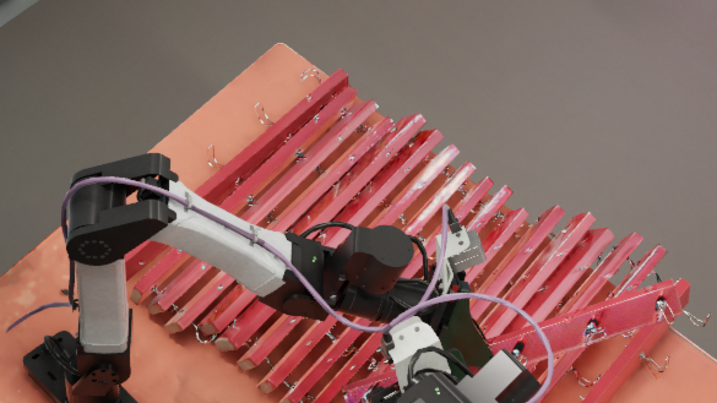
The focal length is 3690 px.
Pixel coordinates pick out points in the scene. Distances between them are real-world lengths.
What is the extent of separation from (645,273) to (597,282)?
0.199 feet

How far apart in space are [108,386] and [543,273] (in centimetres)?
56.0

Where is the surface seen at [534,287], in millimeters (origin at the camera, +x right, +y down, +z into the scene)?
(214, 104, 4478)

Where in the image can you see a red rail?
[579, 229]

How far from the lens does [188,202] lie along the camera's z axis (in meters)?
4.075

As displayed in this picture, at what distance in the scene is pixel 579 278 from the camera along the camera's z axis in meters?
4.487

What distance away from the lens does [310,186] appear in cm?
459.1

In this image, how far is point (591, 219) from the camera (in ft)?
14.888

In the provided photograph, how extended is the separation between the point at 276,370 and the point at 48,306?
0.283 metres

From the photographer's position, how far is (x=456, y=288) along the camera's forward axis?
4.208 m

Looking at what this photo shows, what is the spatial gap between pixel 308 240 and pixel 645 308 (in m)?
0.406

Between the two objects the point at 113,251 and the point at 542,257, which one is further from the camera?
the point at 542,257

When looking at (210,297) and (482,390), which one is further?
(210,297)

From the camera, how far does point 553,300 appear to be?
4.461 metres

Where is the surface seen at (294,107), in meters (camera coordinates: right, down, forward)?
(-0.080, -0.119, 4.644)

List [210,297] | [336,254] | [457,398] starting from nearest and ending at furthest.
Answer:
[457,398] → [336,254] → [210,297]

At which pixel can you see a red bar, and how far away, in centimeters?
(596, 399), 438.6 centimeters

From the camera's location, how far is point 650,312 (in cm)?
428.3

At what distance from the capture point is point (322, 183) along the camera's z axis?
4.567 metres
